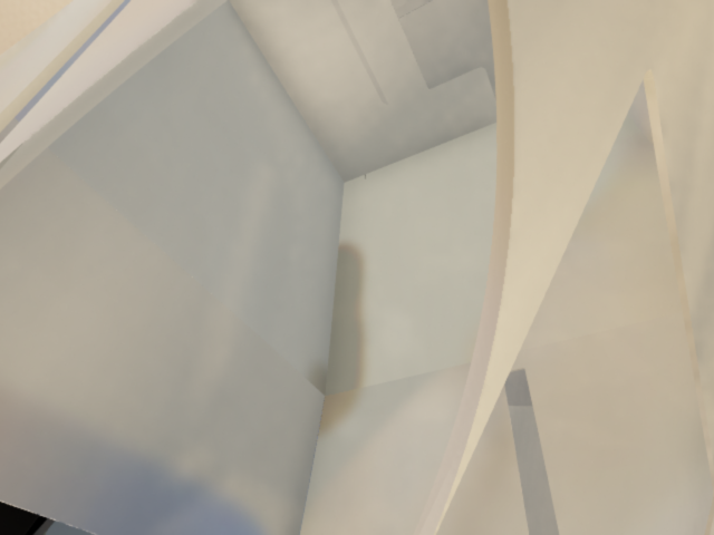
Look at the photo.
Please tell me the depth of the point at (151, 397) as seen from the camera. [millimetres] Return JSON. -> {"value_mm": 84}
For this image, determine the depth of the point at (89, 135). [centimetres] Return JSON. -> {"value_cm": 8.8}
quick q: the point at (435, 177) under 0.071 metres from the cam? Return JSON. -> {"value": false}
